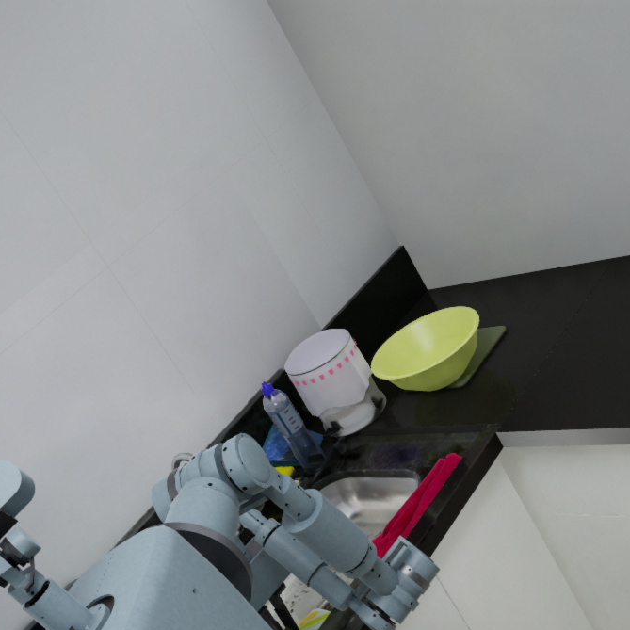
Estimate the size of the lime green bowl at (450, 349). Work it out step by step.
Actual size ≈ 24.1 cm
Edges: (379, 378), (476, 330)
Size in the image = √((476 − 379)² + (378 − 330)²) = 108 px
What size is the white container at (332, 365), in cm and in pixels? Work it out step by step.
Actual size ≈ 25.0 cm
Edges: (309, 337), (361, 429)
Size in the image = √((361 − 309)² + (429 − 337)²) = 106 px
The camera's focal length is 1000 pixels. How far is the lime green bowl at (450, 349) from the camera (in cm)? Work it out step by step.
Depth = focal length × actual size ÷ size in the image = 1000 × 24.1 ÷ 108 = 223.1 cm
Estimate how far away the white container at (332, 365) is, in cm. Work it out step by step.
Depth = focal length × actual size ÷ size in the image = 1000 × 25.0 ÷ 106 = 235.8 cm
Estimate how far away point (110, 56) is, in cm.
216.4
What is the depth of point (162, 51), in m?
2.262
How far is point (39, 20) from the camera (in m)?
2.049
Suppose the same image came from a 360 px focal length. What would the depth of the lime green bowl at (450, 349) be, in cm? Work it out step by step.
Depth = focal length × actual size ÷ size in the image = 360 × 24.1 ÷ 108 = 80.3 cm
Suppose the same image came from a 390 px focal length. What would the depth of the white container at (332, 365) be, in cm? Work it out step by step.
Depth = focal length × actual size ÷ size in the image = 390 × 25.0 ÷ 106 = 92.0 cm
